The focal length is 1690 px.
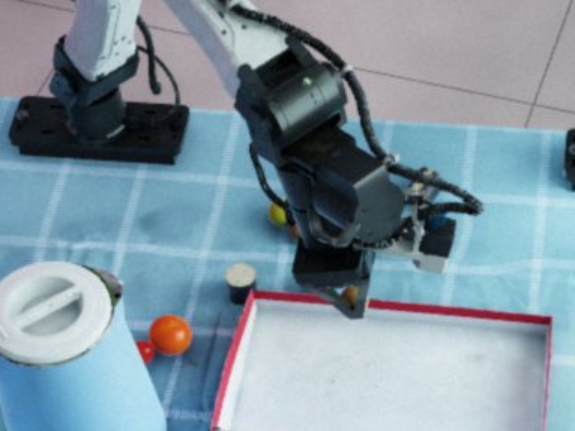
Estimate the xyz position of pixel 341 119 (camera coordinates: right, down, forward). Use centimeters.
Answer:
(4.8, -8.5, 149.2)

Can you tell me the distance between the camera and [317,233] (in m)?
1.498

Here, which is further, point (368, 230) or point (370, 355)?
point (370, 355)

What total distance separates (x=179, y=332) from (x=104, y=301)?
0.217 meters

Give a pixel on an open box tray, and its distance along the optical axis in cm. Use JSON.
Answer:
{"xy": [359, 410], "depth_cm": 166.6}

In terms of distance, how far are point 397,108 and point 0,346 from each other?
139.3 cm

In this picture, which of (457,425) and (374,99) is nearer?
(457,425)

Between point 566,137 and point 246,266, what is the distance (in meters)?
0.383

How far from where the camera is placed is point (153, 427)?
5.296 ft

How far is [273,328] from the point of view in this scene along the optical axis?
1.739m

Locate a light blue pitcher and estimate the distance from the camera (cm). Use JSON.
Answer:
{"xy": [108, 412], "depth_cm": 153.3}

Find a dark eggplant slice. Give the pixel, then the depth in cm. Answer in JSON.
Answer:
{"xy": [236, 286], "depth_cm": 174.0}

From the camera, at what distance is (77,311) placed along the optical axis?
1.510 metres

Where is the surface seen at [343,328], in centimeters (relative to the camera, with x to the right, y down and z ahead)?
(5.7, 11.6, 173.3)

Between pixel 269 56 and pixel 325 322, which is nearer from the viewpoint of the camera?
pixel 269 56

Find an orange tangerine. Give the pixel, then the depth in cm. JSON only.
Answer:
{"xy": [179, 334], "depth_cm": 170.3}

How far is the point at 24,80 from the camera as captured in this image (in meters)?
2.867

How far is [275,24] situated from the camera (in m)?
1.460

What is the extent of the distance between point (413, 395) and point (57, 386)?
37.9 centimetres

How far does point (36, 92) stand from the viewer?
284.6 cm

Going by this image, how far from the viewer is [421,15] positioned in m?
2.903
